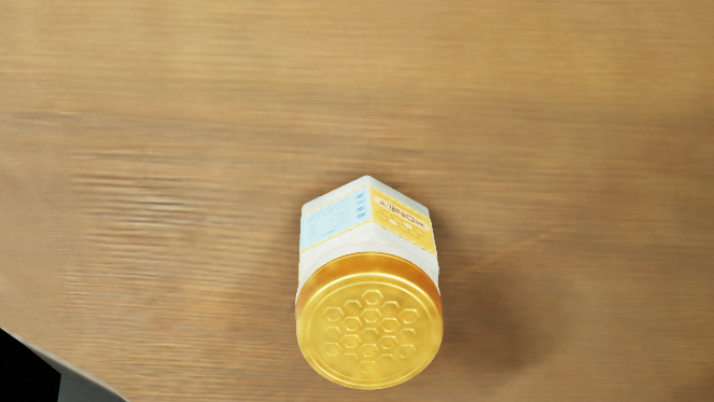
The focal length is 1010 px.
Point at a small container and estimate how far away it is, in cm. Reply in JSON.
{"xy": [375, 208], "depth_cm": 28.2}
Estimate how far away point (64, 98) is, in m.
0.290
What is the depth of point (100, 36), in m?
0.281
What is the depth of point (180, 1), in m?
0.275
